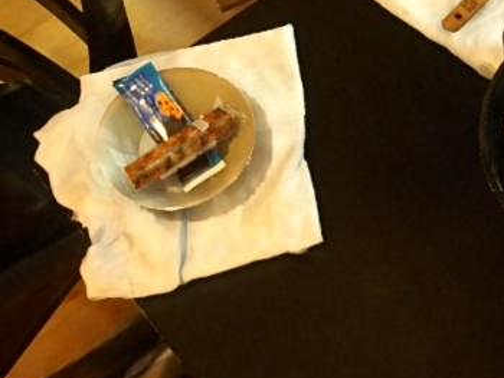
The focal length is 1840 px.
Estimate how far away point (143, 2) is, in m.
2.985
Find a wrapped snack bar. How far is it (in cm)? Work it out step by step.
Pixel: (189, 143)
Opposite edges: (121, 185), (243, 110)
Apparent size = √((243 − 121)² + (185 − 110)²) = 143 px
Actual size ≈ 14.8 cm
Distance from the camera = focal length × actual size ÷ apparent size = 1840 × 14.8 ÷ 143 = 190.4 cm
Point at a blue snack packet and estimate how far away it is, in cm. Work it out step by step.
Pixel: (153, 99)
Opposite edges: (133, 113), (168, 90)
Apparent size = √((168 − 133)² + (113 − 90)²) = 42 px
Actual size ≈ 4.3 cm
Distance from the camera = focal length × actual size ÷ apparent size = 1840 × 4.3 ÷ 42 = 188.4 cm
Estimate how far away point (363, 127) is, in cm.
199.9
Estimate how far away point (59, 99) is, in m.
2.382
